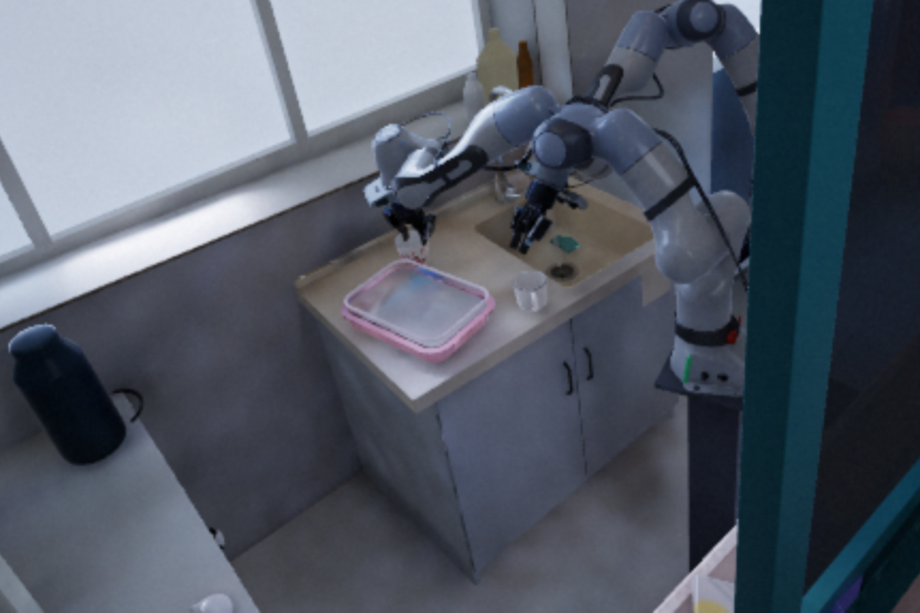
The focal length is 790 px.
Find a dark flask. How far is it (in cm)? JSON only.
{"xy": [60, 364], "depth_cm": 159.5}
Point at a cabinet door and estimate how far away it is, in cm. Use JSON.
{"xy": [504, 475], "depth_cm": 203.2}
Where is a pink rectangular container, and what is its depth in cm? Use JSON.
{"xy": [374, 329], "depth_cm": 186.3}
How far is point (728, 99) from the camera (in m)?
2.967
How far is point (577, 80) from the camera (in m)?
2.338
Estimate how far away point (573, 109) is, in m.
1.570
